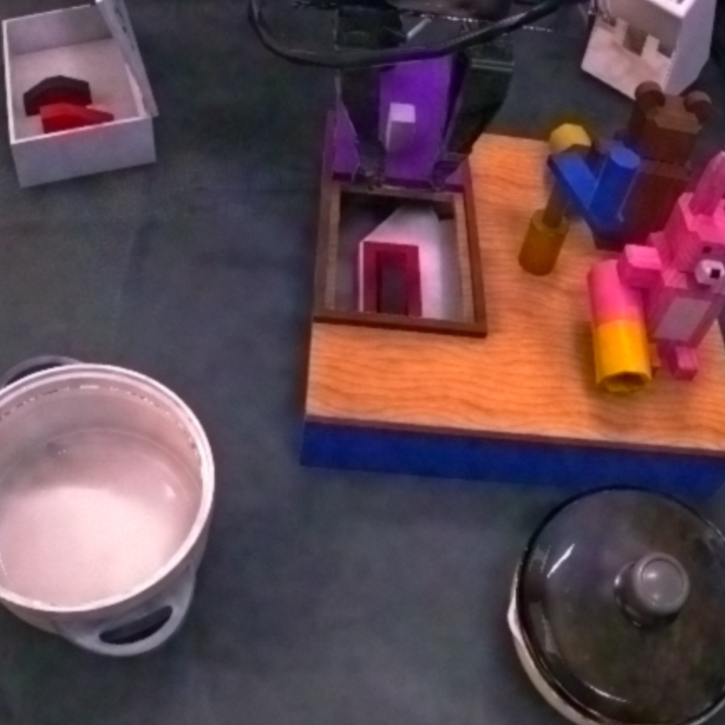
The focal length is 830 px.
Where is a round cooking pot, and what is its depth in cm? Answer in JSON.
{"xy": [106, 496], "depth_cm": 38.7}
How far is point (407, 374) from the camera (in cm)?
37.5
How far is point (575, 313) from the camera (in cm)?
39.7
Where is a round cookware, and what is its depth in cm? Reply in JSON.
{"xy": [658, 590], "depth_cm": 29.9}
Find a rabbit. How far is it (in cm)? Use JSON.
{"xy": [668, 310], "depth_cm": 35.2}
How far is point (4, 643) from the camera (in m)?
0.348
